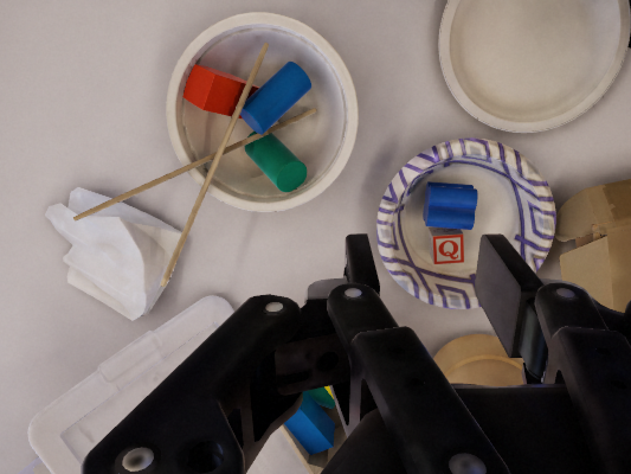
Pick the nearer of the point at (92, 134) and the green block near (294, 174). The green block near (294, 174).
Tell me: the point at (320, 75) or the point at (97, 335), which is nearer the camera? The point at (320, 75).
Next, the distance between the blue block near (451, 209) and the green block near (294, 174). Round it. About 14cm.
